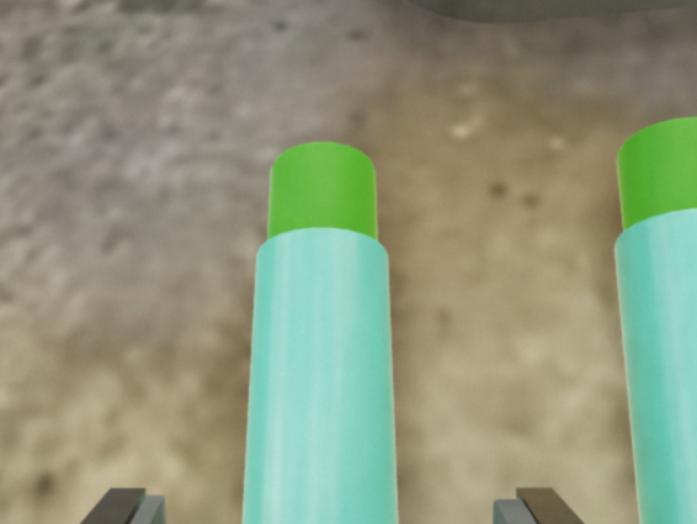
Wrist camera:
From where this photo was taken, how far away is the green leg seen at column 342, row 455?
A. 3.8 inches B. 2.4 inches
A.
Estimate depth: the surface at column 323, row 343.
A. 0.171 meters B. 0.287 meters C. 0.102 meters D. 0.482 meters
C.
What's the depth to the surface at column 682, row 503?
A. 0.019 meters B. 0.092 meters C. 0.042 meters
B.
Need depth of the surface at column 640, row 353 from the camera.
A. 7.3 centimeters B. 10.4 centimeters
B.
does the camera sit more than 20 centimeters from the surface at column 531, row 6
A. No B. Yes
A.
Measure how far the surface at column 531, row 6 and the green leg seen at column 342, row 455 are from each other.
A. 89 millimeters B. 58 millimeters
A.
